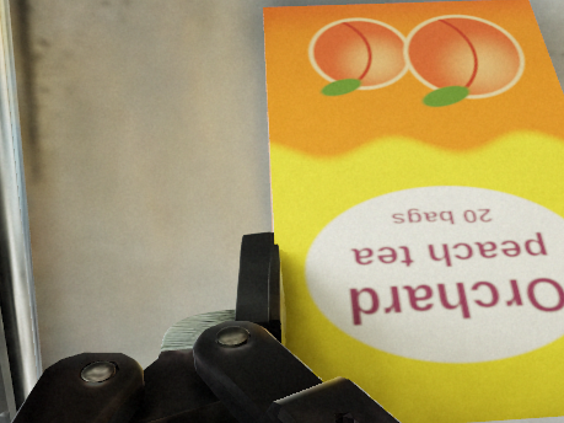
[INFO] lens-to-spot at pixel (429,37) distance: 186 millimetres.
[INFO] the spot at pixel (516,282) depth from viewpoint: 147 millimetres.
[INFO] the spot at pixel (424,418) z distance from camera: 133 millimetres.
